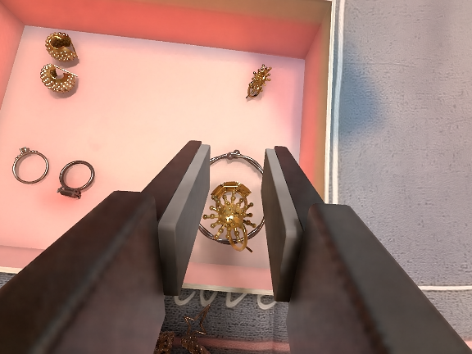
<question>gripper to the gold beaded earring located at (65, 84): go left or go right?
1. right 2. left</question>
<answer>2</answer>
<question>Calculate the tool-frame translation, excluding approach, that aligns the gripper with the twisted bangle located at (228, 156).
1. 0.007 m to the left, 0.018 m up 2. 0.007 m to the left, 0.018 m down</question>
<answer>2</answer>
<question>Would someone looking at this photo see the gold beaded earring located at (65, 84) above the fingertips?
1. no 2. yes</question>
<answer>2</answer>
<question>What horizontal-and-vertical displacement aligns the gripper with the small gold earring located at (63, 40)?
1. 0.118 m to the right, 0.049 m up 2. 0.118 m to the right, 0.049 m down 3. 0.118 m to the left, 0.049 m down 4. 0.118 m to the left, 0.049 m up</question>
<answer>4</answer>
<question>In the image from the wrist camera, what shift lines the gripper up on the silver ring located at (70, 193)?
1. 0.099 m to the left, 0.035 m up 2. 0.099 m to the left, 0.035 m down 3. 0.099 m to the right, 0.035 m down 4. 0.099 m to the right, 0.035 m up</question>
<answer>2</answer>
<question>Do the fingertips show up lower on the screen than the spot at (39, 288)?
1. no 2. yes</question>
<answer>1</answer>
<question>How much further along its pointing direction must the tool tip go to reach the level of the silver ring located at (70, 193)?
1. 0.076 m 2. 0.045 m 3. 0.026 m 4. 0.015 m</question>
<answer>2</answer>
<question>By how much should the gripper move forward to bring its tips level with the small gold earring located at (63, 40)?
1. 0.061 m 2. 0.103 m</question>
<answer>2</answer>
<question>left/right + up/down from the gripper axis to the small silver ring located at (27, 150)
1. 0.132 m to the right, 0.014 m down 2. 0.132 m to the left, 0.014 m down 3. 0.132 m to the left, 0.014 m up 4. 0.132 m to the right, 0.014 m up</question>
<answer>2</answer>
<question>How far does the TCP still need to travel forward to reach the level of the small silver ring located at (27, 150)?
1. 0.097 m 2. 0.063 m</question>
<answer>2</answer>
